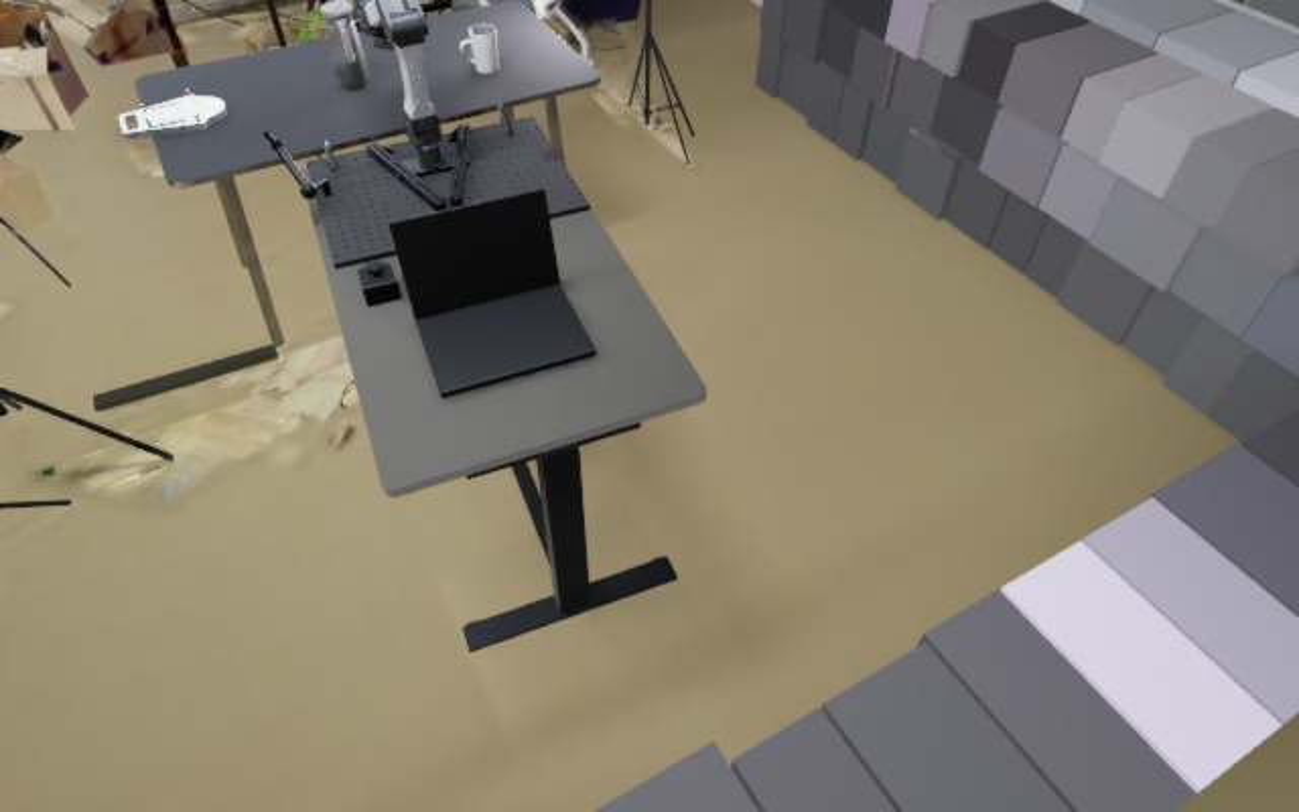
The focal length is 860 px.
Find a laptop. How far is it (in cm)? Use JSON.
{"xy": [512, 283], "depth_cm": 196.2}
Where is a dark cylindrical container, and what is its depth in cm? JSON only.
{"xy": [354, 65], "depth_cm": 257.8}
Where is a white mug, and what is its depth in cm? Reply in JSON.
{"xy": [480, 45], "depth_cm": 264.5}
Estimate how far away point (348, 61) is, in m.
2.533
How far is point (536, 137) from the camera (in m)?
2.458
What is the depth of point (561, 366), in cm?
184.6
